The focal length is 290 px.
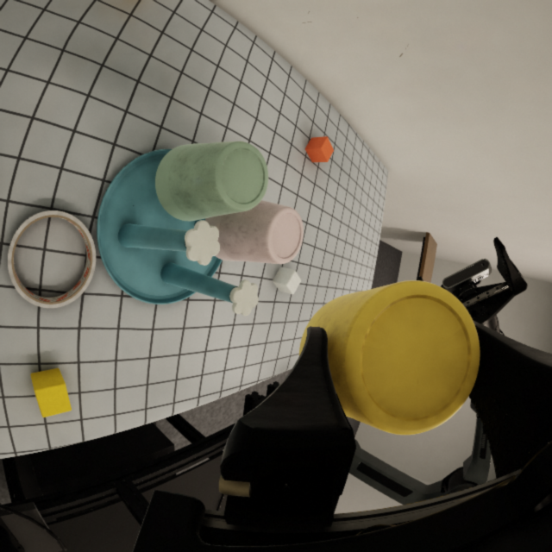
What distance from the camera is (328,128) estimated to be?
0.538 metres

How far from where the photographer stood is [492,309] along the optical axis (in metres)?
0.289

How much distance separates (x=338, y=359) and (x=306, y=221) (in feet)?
1.531

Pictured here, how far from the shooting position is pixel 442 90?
36.8 centimetres

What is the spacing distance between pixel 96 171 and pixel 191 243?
0.501 ft

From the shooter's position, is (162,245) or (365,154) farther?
(365,154)

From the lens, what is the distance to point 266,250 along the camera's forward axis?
25.6 cm

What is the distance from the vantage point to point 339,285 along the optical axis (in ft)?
2.329

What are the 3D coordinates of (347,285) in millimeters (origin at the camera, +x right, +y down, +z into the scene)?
(190, 24, 748)

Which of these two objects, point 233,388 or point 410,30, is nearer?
point 410,30

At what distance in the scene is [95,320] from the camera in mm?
264

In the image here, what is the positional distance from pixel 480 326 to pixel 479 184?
902 millimetres

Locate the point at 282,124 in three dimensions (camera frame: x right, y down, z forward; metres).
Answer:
(0.011, -0.251, 0.430)

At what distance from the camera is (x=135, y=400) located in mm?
317

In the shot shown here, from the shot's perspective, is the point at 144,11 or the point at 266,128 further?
the point at 266,128

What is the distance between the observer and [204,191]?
20.1 cm

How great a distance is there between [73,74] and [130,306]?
10.26 inches
